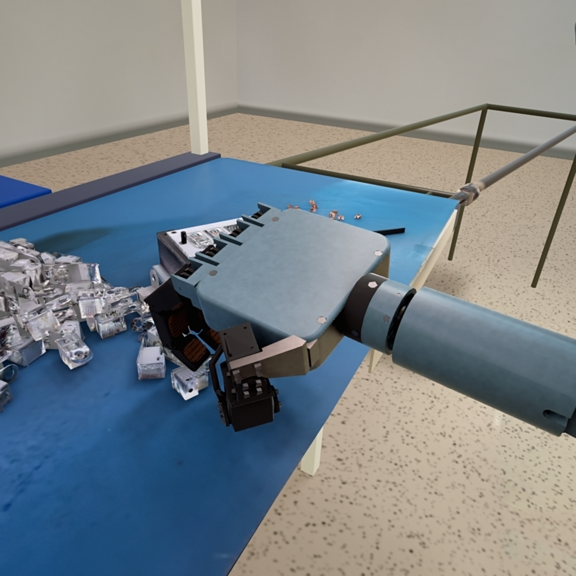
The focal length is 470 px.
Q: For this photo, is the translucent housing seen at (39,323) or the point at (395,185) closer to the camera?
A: The translucent housing seen at (39,323)
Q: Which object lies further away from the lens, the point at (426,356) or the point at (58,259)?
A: The point at (58,259)
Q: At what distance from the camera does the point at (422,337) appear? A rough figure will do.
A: 10 in
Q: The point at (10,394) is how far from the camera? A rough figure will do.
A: 15 in
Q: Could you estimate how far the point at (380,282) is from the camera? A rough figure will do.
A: 11 in
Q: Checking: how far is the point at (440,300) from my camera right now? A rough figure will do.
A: 10 in
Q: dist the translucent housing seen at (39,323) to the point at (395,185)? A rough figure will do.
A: 32 in
